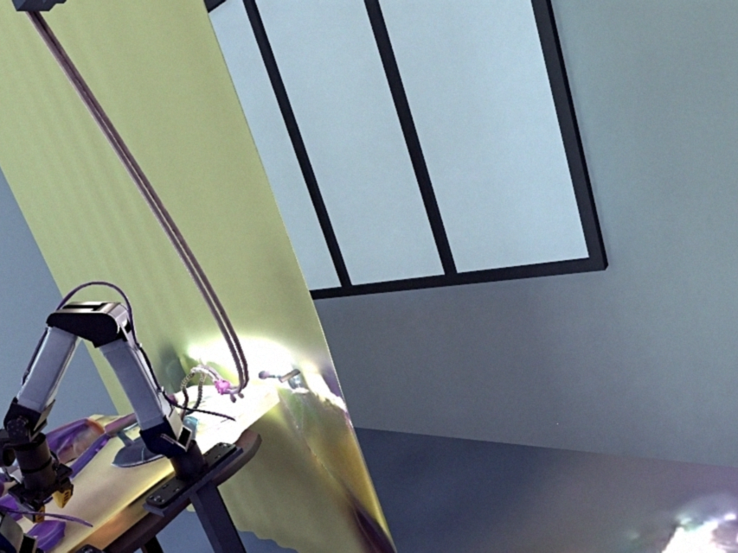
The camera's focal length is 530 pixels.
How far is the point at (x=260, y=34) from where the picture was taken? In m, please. roughly 2.08 meters
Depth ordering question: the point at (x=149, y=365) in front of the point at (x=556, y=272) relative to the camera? yes
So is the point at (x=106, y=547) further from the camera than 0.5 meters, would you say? yes
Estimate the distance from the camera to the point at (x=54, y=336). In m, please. roughly 1.03 meters
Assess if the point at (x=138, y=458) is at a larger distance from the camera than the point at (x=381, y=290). no
